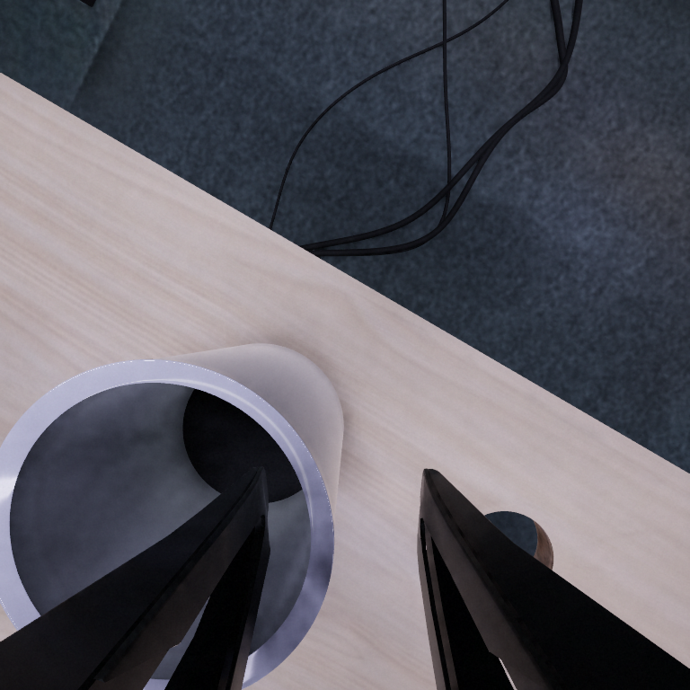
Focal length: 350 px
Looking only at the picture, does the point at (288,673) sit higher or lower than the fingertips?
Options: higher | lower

lower

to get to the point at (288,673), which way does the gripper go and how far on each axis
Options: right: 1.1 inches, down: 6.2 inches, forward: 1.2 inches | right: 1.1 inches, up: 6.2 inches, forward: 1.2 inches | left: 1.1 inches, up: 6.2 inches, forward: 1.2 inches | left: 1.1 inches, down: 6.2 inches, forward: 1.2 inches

left: 1.1 inches, down: 6.2 inches, forward: 1.2 inches

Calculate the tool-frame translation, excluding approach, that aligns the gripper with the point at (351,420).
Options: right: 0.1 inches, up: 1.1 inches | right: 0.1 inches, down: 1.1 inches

right: 0.1 inches, down: 1.1 inches

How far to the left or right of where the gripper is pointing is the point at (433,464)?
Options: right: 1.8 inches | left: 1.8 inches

right: 1.8 inches

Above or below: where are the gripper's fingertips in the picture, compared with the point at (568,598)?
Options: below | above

above

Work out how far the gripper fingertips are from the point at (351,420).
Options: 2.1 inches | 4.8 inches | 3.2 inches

3.2 inches

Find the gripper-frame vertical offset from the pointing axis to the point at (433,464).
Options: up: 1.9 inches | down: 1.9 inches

down: 1.9 inches

